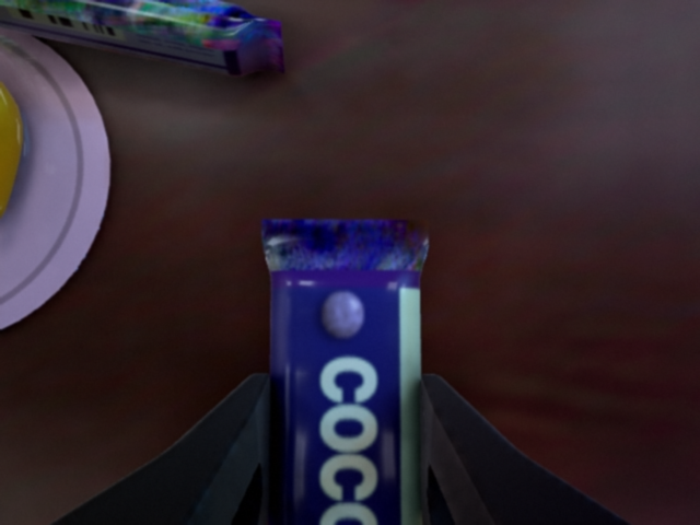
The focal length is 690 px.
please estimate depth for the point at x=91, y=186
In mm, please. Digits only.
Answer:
160
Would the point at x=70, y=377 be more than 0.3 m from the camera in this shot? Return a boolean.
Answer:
False
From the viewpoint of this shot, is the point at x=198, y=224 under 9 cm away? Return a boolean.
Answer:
False
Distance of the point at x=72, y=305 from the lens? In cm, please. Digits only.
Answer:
15.8
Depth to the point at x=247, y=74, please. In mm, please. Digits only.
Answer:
165
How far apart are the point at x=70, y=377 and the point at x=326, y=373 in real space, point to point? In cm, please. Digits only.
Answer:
7.6
